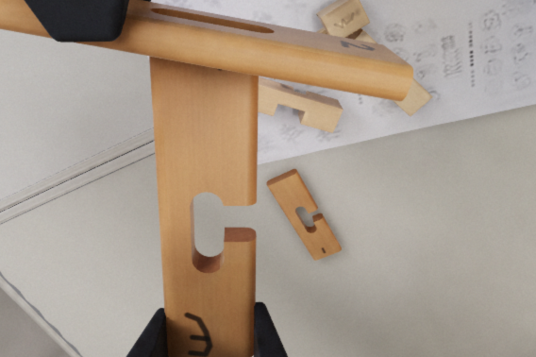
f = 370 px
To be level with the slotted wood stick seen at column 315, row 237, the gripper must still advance 17.1 centimeters.
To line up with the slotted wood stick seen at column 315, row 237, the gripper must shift right.
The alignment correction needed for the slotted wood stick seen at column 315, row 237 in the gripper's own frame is 7.7 centimeters to the right and 12.3 centimeters down.
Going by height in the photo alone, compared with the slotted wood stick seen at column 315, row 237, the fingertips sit lower.
